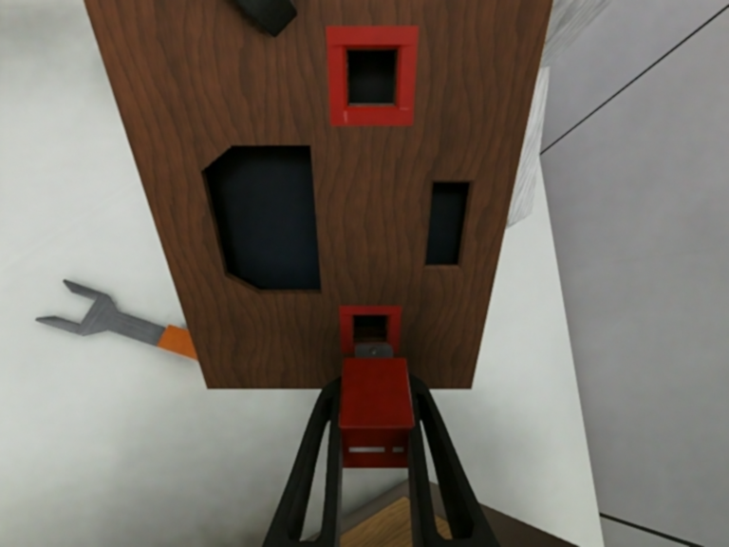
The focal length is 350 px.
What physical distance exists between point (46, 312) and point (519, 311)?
386mm

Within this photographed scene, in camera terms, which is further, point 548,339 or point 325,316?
point 548,339

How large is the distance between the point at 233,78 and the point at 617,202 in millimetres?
378

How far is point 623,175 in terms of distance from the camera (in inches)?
13.60

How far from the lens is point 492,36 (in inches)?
3.94

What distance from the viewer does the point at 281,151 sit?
0.421 feet

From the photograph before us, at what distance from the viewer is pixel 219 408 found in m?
0.242

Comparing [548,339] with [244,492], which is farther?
[548,339]

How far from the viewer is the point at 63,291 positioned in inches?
9.19

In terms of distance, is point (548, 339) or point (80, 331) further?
point (548, 339)

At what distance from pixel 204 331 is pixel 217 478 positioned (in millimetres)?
135

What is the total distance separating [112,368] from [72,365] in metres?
0.022

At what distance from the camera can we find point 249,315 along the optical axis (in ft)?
0.489

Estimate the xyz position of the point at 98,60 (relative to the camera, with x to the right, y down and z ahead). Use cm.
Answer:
(-22.2, -17.8, 29.2)

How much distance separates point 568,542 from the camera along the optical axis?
144 mm

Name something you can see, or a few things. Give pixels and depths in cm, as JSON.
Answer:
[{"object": "wrench", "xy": [106, 314], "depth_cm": 23.4}, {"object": "red block", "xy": [383, 399], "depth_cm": 10.7}]

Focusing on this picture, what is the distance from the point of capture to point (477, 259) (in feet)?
0.444

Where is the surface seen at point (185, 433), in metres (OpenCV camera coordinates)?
(-0.118, 0.106, 0.231)
